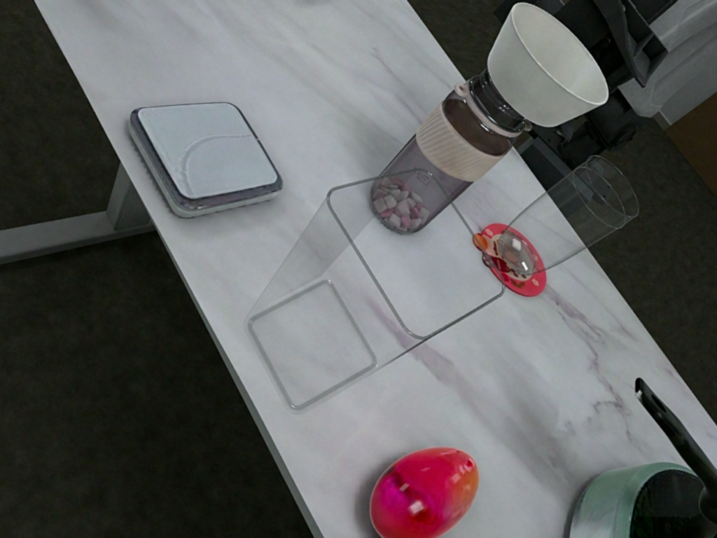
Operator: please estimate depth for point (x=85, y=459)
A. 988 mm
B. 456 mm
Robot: A
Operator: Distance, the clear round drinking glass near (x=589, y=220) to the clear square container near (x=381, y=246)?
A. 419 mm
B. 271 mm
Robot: B
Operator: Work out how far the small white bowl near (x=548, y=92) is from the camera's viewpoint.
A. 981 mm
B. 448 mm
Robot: B
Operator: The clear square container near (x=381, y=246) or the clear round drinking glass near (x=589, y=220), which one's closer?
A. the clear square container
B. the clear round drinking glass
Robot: A
